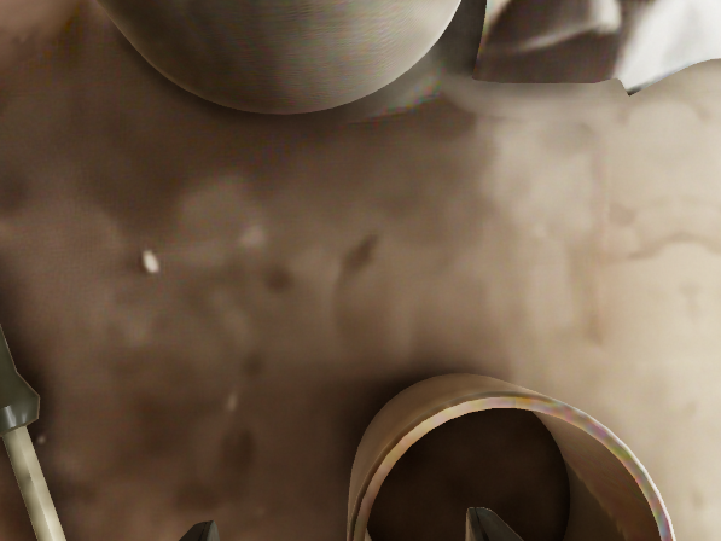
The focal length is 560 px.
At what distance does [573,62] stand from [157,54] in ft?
0.356

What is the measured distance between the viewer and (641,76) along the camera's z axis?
0.147 meters

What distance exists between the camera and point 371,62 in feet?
0.433

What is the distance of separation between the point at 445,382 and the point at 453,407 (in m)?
0.026

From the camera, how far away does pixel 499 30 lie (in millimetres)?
148

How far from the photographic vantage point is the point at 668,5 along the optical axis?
0.455 feet

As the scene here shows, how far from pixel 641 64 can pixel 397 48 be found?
0.218ft

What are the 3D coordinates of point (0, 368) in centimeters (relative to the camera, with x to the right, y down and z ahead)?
(-9.1, 2.4, 14.1)

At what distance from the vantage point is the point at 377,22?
11.3cm

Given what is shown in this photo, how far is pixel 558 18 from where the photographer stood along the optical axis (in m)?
0.145

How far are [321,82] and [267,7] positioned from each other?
37 millimetres

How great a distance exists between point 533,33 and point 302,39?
7.1cm

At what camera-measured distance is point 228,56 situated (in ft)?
0.387

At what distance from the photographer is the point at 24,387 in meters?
0.142

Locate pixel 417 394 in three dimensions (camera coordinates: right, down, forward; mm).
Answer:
(13, 28, 132)

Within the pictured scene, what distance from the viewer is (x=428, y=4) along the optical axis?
0.397 feet

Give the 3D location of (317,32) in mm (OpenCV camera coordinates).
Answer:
(-9, -48, 109)
